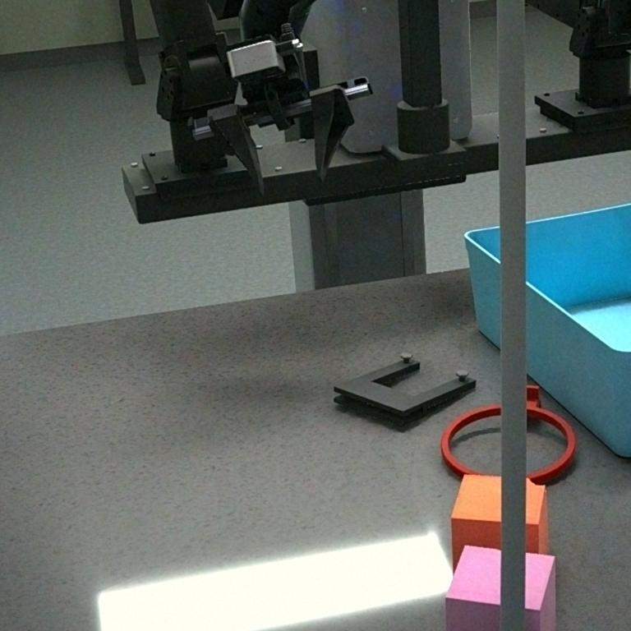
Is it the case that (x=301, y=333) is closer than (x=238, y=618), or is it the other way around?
(x=238, y=618)

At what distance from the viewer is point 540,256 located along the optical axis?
1314 millimetres

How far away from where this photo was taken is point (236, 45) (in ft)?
3.620

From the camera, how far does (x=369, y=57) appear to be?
57.16 inches

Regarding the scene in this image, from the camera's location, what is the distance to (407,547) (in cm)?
96.0

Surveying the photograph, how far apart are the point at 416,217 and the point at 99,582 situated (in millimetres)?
953

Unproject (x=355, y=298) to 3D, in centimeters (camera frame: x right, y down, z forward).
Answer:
(4.4, -1.9, 142.2)

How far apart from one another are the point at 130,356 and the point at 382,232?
0.565m

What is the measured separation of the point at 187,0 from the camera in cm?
138.1

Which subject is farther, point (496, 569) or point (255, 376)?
point (255, 376)

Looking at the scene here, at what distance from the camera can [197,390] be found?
4.056ft

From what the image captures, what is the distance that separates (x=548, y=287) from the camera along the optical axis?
4.358 ft

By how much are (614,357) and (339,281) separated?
805 millimetres

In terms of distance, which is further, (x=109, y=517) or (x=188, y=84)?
(x=188, y=84)

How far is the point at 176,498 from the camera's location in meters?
1.052

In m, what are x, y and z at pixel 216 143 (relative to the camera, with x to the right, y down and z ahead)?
(-0.112, -0.194, 1.438)

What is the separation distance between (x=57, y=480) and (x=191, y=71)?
1.639 feet
